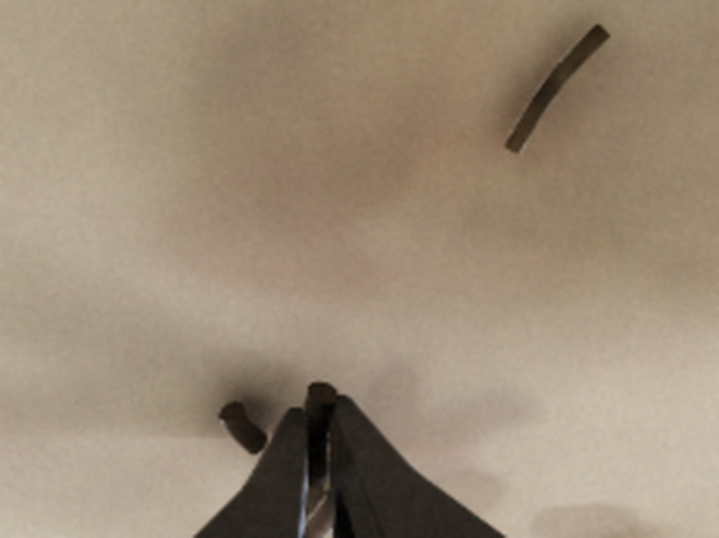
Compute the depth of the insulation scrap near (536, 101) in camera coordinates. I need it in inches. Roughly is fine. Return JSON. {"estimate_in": 3}
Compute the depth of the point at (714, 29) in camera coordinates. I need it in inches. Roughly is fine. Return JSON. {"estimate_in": 3}
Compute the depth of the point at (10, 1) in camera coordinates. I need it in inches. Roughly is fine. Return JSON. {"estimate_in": 3}
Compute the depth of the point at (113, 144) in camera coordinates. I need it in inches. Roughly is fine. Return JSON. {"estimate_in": 3}
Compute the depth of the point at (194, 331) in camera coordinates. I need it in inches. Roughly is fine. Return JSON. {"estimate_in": 4}
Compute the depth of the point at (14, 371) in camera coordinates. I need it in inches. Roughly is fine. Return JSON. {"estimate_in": 4}
